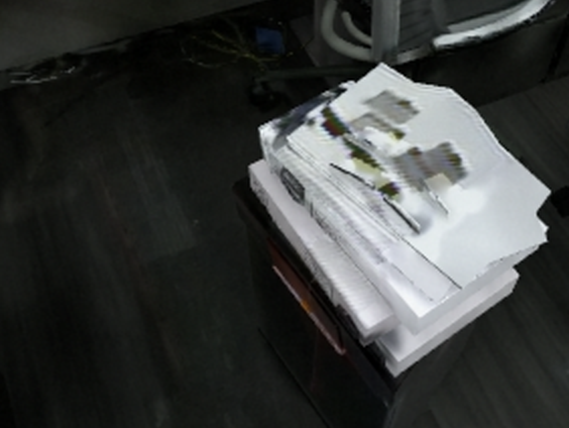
Estimate the distance from the camera to the spot at <438, 394>. Tell me briefly.
Close to 1.40 m.
Is the distance from the camera to the printed sheet near <414, 146> smaller than the distance from the camera to the spot at <279, 53>? Answer yes or no.
Yes
How far do you reckon the printed sheet near <414, 146> is from the flat carton near <354, 247>? Answer in a sentence.
They're about 0.16 m apart.
Checking: how far is the spot at <279, 53> from the spot at <174, 101>? Tell me briefly.
Roughly 0.33 m in a straight line.
